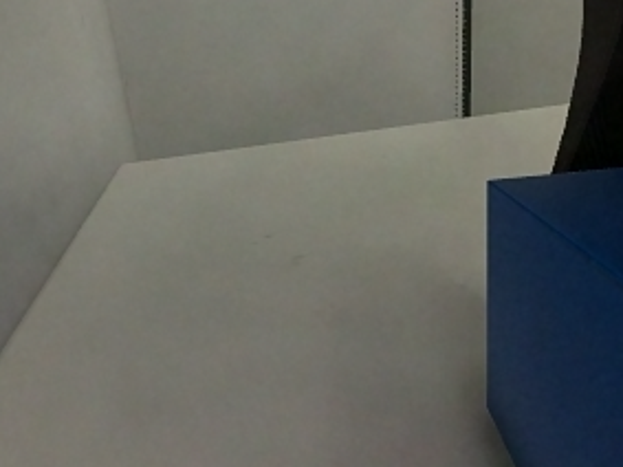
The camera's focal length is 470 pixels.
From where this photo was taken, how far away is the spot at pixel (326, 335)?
133 mm
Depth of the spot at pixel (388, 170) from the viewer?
292 mm
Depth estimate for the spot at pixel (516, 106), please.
732 mm
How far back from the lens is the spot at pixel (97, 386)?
125 mm
